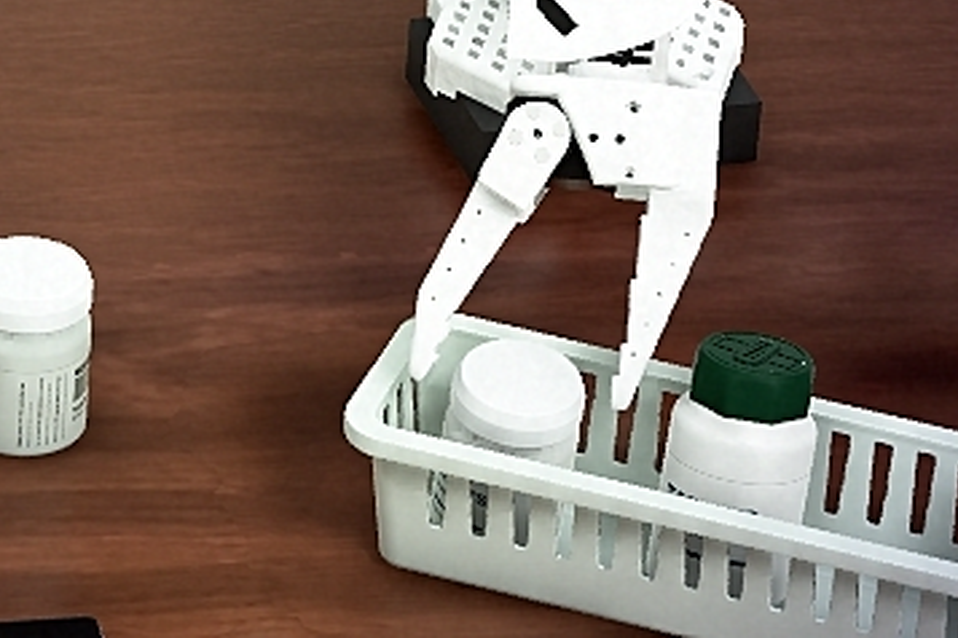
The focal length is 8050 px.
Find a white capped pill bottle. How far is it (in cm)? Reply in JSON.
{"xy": [28, 282], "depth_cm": 252.5}
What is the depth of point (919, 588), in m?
2.50
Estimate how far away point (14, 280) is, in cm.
252.6
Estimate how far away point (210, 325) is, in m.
2.62
